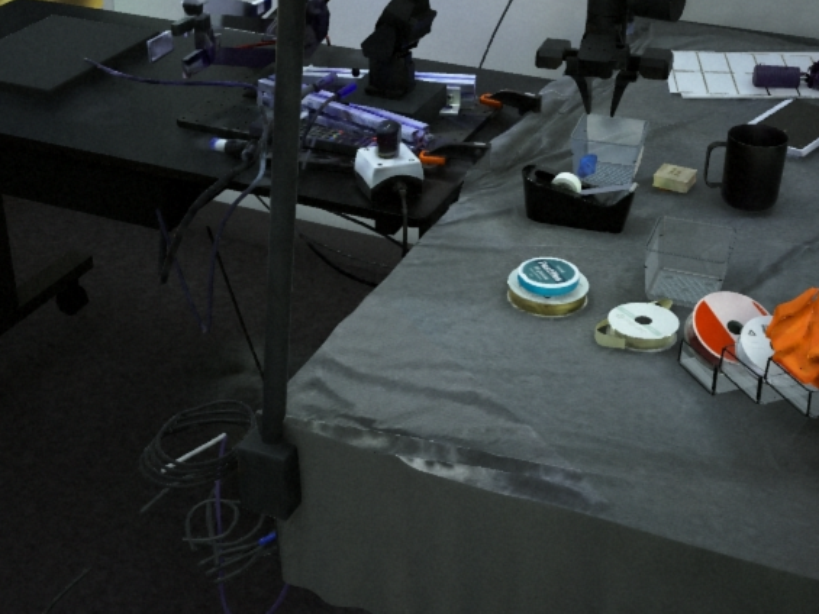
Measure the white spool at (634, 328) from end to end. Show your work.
Actual size ~ 10.0 cm
Edges: (595, 333), (679, 323)
Size in the image = sqrt((679 - 595)**2 + (333 - 323)**2) = 85 px
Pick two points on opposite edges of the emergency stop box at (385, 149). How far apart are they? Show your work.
Actual size ~ 11.1 cm
Edges: (381, 121), (393, 198)
Size in the image = sqrt((393 - 381)**2 + (198 - 121)**2) = 78 px
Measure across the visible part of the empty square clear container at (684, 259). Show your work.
Actual size ~ 9.6 cm
Edges: (645, 254), (725, 269)
Size in the image = sqrt((725 - 645)**2 + (269 - 254)**2) = 81 px
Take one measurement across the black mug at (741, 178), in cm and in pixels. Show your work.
Actual size ~ 12.4 cm
Edges: (735, 208), (752, 124)
Size in the image = sqrt((752 - 735)**2 + (208 - 124)**2) = 86 px
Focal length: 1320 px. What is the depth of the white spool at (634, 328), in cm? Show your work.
Distance = focal length * actual size / size in the image = 1320 * 10.0 / 85 = 155.3 cm
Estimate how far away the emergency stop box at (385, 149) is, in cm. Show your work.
Distance = focal length * actual size / size in the image = 1320 * 11.1 / 78 = 187.8 cm
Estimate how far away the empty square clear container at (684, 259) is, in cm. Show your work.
Distance = focal length * actual size / size in the image = 1320 * 9.6 / 81 = 156.4 cm
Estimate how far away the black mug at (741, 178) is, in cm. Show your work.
Distance = focal length * actual size / size in the image = 1320 * 12.4 / 86 = 190.3 cm
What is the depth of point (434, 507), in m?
1.37
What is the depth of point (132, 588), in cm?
223.5
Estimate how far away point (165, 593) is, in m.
2.23
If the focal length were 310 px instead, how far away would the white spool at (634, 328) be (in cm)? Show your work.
Distance = focal length * actual size / size in the image = 310 * 10.0 / 85 = 36.5 cm
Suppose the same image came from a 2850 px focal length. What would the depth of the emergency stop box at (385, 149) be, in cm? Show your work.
Distance = focal length * actual size / size in the image = 2850 * 11.1 / 78 = 405.6 cm
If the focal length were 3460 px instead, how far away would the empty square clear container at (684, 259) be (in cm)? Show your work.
Distance = focal length * actual size / size in the image = 3460 * 9.6 / 81 = 410.1 cm
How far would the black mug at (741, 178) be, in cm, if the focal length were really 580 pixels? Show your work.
Distance = focal length * actual size / size in the image = 580 * 12.4 / 86 = 83.6 cm
